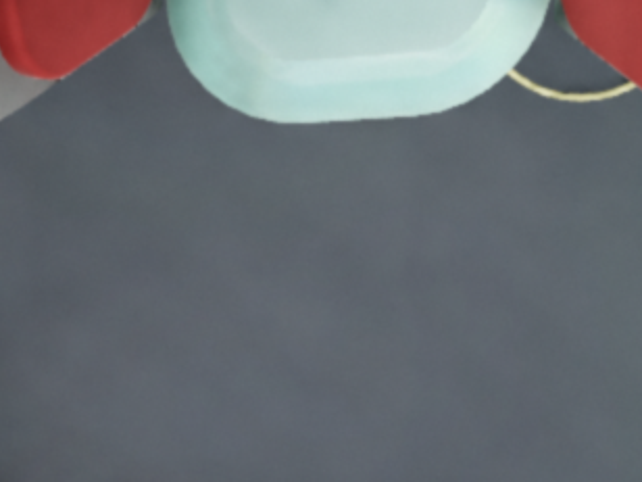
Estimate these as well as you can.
**how much further back is the point at <574, 99> compared to the point at <330, 113>
Use inches. Leave out the unit.**
3.8

**how far is it the point at <63, 61> to the point at <574, 99>
Use inches. Leave out the unit.**
5.4

**Quick one: depth of the point at <86, 11> (inches)? Leave out the unit.**
4.6

**how far between the point at <53, 38> and the point at <219, 13>
Use inches. Leave out the unit.**
0.9

